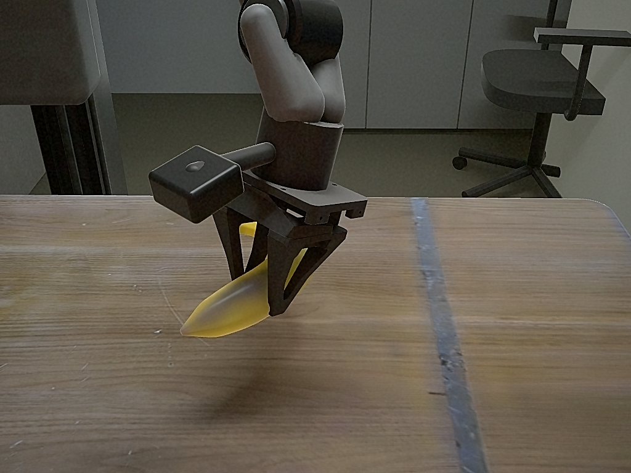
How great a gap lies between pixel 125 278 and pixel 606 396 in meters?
0.436

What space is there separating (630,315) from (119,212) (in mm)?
531

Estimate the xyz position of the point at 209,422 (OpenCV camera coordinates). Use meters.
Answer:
(-0.078, 0.138, 0.501)

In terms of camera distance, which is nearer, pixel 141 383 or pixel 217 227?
pixel 217 227

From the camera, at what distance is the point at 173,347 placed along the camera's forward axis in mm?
570

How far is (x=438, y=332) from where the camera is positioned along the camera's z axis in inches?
23.08

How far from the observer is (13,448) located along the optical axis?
480 mm

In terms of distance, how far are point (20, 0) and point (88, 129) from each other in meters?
0.252

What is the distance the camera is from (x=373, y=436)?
49.0 centimetres

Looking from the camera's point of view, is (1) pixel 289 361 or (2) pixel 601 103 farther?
(2) pixel 601 103

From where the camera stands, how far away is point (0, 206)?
766 millimetres

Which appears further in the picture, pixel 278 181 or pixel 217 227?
pixel 217 227

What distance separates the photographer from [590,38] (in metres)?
1.910

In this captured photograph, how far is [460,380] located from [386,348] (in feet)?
0.217

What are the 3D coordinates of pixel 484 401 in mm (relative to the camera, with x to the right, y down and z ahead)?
(130, 126, 519)

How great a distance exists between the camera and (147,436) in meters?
0.490

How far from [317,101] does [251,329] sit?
23.1 centimetres

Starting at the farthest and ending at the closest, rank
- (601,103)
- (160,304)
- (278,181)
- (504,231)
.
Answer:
1. (601,103)
2. (504,231)
3. (160,304)
4. (278,181)

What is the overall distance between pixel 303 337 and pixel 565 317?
23.5 cm

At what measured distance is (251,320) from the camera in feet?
1.597

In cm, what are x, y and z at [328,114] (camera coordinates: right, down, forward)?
(0.9, -8.3, 45.8)

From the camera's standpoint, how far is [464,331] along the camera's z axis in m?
0.588

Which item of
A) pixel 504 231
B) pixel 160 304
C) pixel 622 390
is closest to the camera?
pixel 622 390
